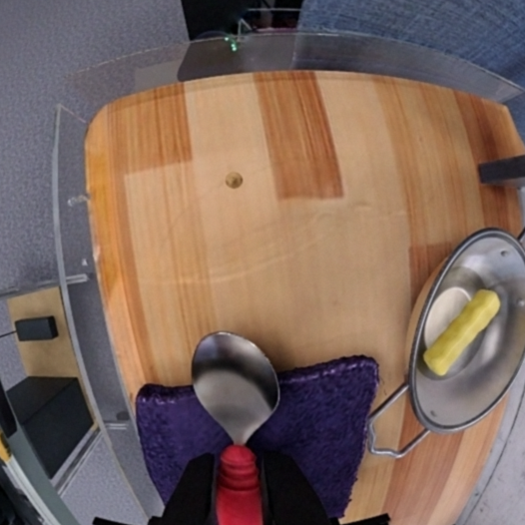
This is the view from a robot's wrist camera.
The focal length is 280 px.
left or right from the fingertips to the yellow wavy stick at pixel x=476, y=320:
right
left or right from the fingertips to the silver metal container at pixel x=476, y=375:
right
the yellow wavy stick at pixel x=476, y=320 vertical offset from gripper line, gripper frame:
up: 6.0 cm
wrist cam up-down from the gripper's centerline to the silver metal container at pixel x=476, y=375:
up: 2.6 cm
